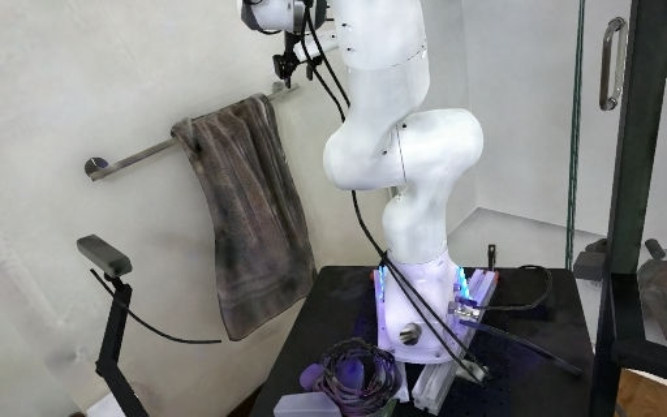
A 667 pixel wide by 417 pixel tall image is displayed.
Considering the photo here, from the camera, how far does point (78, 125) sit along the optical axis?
1039mm

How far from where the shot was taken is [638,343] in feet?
1.352

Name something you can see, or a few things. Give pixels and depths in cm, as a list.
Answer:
- coiled cable (364, 349): 75.0 cm
- towel (222, 143): 123.8 cm

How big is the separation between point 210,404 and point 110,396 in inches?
16.01

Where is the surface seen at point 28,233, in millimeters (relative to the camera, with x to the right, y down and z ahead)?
(-726, 60, 1014)

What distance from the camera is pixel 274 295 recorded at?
4.694 feet

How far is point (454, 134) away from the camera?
0.633 meters

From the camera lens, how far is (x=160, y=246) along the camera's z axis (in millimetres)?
1248

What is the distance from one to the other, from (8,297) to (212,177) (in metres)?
0.565

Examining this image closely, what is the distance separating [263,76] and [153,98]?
14.32 inches

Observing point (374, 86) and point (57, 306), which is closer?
point (374, 86)

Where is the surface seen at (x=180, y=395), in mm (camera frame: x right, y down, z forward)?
(-502, 614, 1401)

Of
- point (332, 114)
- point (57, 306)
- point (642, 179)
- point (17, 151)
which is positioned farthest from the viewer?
point (332, 114)

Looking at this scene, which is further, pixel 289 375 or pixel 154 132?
pixel 154 132

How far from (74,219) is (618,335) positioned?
3.755ft

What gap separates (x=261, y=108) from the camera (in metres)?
1.277

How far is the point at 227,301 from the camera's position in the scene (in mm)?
1302

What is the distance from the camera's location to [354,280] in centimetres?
105.8
